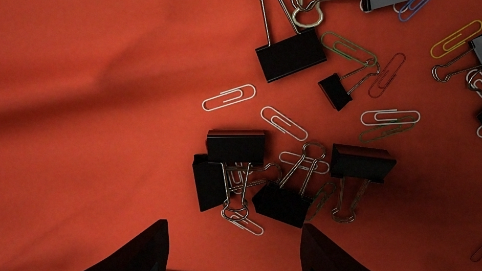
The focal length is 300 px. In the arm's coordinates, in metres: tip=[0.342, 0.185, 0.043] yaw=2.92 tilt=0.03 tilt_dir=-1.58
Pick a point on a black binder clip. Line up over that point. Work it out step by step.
Black binder clip: at (224, 148)
Where the gripper would land: (237, 161)
Offset right in the image ≈ -0.007 m
Offset up in the image ≈ 0.009 m
Image right, in the arm's axes = (cos(yaw), sin(yaw)) = (cos(2.92), sin(2.92)) = (-0.976, 0.220)
Image up, in the arm's axes = (-sin(yaw), cos(yaw)) = (-0.220, -0.976)
Move = offset right × image right + offset up × image up = -0.007 × (-0.976, 0.220) + 0.009 × (-0.220, -0.976) = (0.005, -0.010) m
Goal = tip + move = (0.342, 0.185) + (0.005, -0.010) = (0.347, 0.175) m
Distance to move = √(0.005² + (-0.010)²) = 0.011 m
Lined up before moving (within 0.02 m)? 0.011 < 0.02, so yes
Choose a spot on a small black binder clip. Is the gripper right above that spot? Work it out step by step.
Small black binder clip: at (333, 95)
Where the gripper would land: (237, 161)
Offset right in the image ≈ 0.050 m
Offset up in the image ≈ 0.038 m
Image right, in the arm's axes = (cos(yaw), sin(yaw)) = (cos(2.92), sin(2.92)) = (-0.976, 0.220)
Image up, in the arm's axes = (-sin(yaw), cos(yaw)) = (-0.220, -0.976)
Move = offset right × image right + offset up × image up = 0.050 × (-0.976, 0.220) + 0.038 × (-0.220, -0.976) = (-0.057, -0.026) m
Goal = tip + move = (0.342, 0.185) + (-0.057, -0.026) = (0.285, 0.159) m
Distance to move = √((-0.057)² + (-0.026)²) = 0.063 m
Lined up (within 0.02 m)? 0.063 ≥ 0.02, so no
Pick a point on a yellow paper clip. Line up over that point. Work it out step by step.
Yellow paper clip: at (432, 54)
Where the gripper would land: (237, 161)
Offset right in the image ≈ 0.100 m
Offset up in the image ≈ 0.060 m
Image right, in the arm's axes = (cos(yaw), sin(yaw)) = (cos(2.92), sin(2.92)) = (-0.976, 0.220)
Image up, in the arm's axes = (-sin(yaw), cos(yaw)) = (-0.220, -0.976)
Move = offset right × image right + offset up × image up = 0.100 × (-0.976, 0.220) + 0.060 × (-0.220, -0.976) = (-0.111, -0.037) m
Goal = tip + move = (0.342, 0.185) + (-0.111, -0.037) = (0.231, 0.148) m
Distance to move = √((-0.111)² + (-0.037)²) = 0.117 m
Lined up before moving (within 0.02 m)? 0.117 ≥ 0.02, so no
